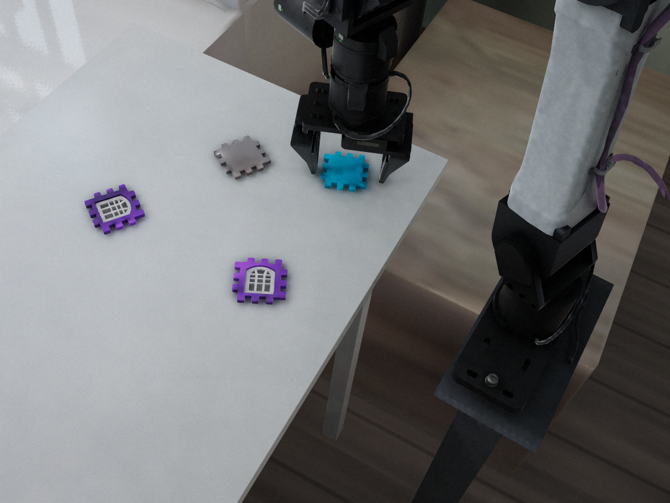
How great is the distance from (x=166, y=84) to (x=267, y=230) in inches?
9.95

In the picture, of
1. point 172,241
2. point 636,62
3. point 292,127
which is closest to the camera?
point 636,62

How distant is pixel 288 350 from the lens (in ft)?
2.331

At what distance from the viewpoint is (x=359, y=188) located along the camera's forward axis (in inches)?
32.85

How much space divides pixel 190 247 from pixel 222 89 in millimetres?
239

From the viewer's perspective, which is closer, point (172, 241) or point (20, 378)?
point (20, 378)

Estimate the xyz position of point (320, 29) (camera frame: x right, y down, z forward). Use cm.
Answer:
(-1.4, -20.9, 70.8)

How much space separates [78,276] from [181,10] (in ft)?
1.737

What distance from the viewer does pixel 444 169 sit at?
2.861 ft

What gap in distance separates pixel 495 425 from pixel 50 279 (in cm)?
44.6

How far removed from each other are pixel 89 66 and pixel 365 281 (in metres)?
0.445

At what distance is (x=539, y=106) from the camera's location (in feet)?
1.771

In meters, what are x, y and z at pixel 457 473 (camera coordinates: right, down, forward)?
(0.158, 0.286, 0.973)

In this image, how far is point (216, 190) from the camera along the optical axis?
819 millimetres

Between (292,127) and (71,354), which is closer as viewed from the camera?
(71,354)

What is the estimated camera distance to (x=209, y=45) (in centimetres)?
106.8

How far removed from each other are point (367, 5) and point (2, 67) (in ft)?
2.019

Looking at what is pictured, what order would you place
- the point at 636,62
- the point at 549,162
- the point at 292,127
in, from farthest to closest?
the point at 292,127, the point at 549,162, the point at 636,62

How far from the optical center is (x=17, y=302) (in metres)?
0.718

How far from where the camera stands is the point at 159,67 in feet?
3.041

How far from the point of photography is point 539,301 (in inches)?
24.77

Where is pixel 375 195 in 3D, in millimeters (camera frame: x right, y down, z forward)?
(45, -62, 833)
